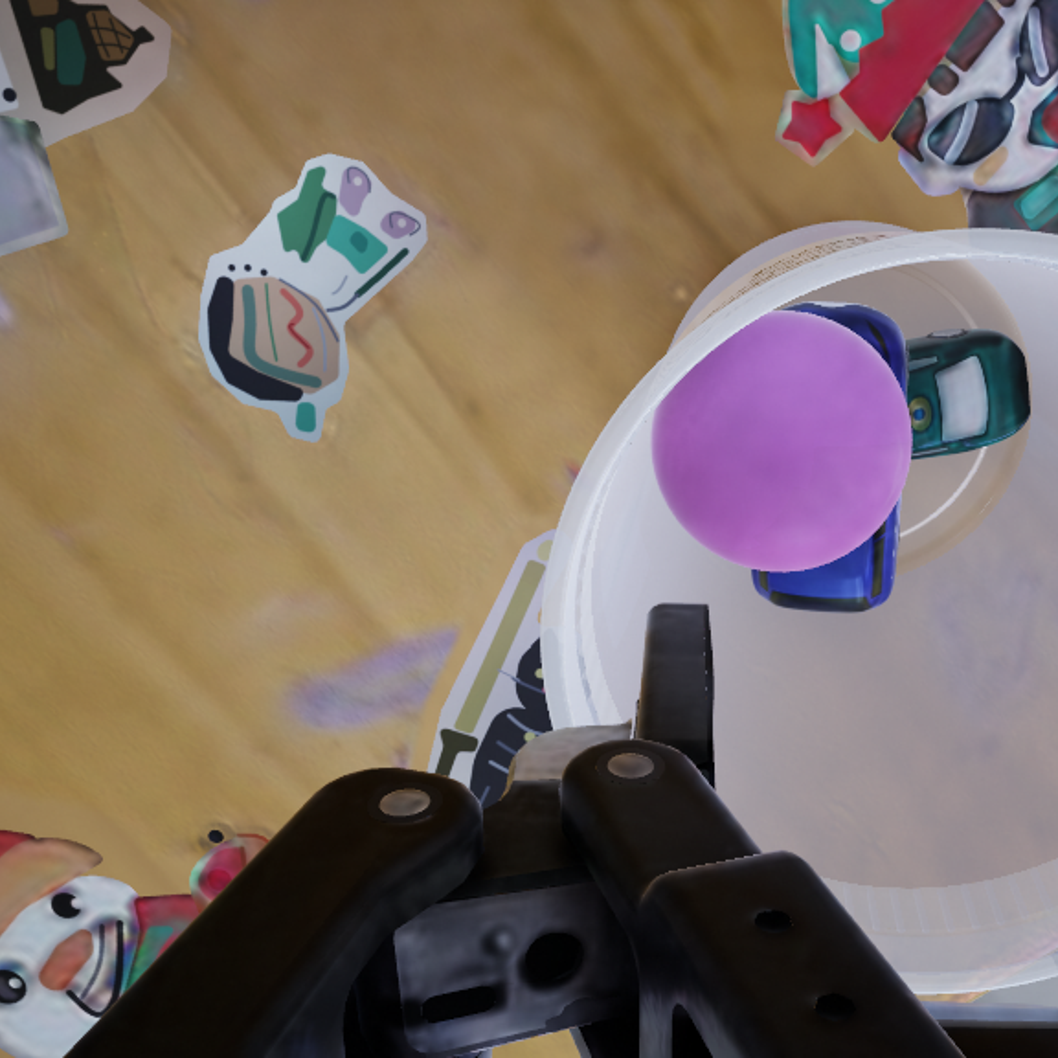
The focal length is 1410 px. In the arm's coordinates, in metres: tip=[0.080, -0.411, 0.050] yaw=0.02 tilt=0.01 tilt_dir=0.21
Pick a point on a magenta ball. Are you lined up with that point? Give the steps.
Magenta ball: pixel (799, 487)
Going straight down, the gripper lands at: (840, 473)
Offset right in the image ≈ -0.007 m
Offset up in the image ≈ -0.002 m
Image right, in the arm's axes = (cos(yaw), sin(yaw)) = (cos(0.02), sin(0.02)) = (1.000, 0.020)
Image up, in the arm's axes = (-sin(yaw), cos(yaw)) = (-0.020, 1.000)
Move = offset right · image right + offset up · image up = -0.007 · (1.000, 0.020) + (-0.002) · (-0.020, 1.000) = (-0.007, -0.002) m
New position = tip + move = (0.080, -0.411) + (-0.007, -0.002) = (0.073, -0.413) m
Length of the move = √((-0.007)² + (-0.002)²) = 0.007 m
Lined up (within 0.02 m)? 0.007 < 0.02, so yes
